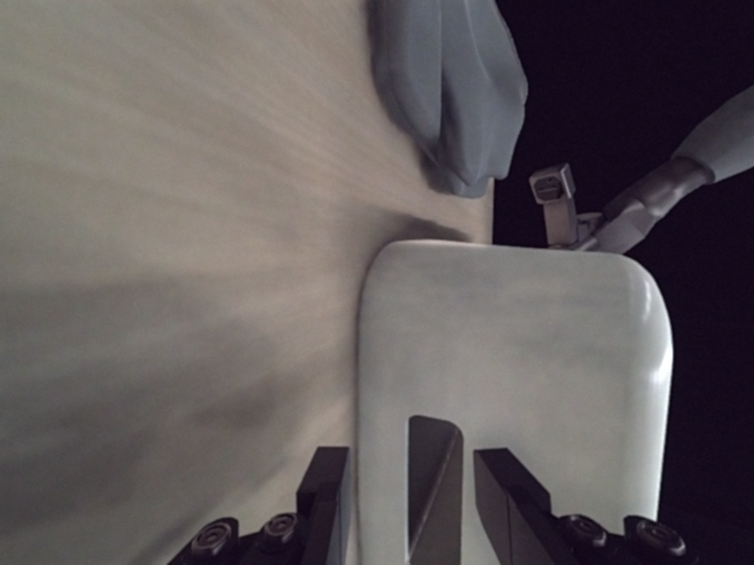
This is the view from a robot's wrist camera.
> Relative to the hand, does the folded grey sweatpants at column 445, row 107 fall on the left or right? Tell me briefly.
That's right.
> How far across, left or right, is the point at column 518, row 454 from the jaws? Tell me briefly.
3.6 cm right, roughly.
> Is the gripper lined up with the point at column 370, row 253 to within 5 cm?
no
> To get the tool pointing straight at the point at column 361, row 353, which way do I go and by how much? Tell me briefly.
Translate 1.5 cm left and 2.5 cm up.
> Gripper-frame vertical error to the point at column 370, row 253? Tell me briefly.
It's 6.6 cm up in the gripper's frame.
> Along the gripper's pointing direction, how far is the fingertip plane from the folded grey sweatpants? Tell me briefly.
6.2 cm or so.
